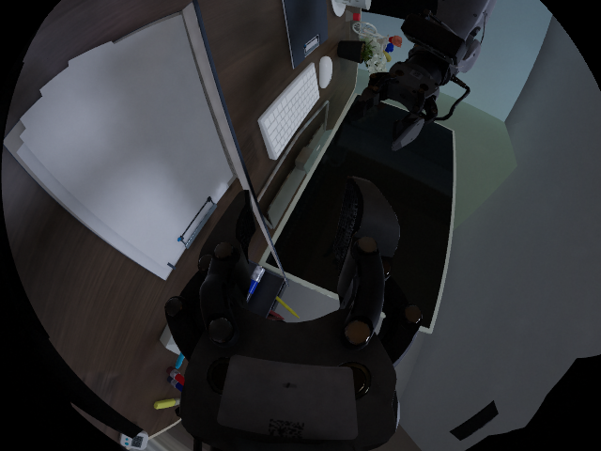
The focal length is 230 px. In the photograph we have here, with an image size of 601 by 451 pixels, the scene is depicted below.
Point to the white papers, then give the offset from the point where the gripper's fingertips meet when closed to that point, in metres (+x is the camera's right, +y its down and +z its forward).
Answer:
(138, 152), offset (-0.188, -0.066, 0.076)

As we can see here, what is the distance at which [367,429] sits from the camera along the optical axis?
0.153ft

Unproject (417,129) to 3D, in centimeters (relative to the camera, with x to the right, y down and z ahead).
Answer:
(14.5, -12.0, 23.8)

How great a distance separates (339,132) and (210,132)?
445 mm

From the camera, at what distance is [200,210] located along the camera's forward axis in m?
0.36

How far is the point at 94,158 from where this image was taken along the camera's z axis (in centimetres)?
15.7

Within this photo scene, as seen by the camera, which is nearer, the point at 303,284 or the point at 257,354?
the point at 257,354

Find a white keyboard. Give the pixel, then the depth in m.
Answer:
[306,89], 0.536 m

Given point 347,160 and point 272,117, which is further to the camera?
point 347,160

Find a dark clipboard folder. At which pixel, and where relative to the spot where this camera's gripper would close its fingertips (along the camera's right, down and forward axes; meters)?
(314,33), offset (0.038, -0.486, 0.314)

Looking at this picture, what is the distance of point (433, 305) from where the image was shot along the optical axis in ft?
1.38

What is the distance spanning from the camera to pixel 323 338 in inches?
2.61

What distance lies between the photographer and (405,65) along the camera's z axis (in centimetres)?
23.7

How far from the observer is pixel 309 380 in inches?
2.28

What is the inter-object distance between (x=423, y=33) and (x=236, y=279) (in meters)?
0.27

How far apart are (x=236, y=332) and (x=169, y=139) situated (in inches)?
10.89

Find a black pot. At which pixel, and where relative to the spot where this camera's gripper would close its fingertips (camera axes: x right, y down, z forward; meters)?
[345,52], offset (0.162, -0.601, 0.503)

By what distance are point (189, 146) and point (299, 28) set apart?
0.38 metres

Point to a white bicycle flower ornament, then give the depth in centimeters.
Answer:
(390,46), 76.5 centimeters

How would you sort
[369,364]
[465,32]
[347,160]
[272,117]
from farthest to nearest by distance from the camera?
1. [347,160]
2. [272,117]
3. [465,32]
4. [369,364]

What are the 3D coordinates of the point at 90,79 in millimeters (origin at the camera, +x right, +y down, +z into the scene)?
(-197, -137, 114)

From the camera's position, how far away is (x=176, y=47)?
0.600ft
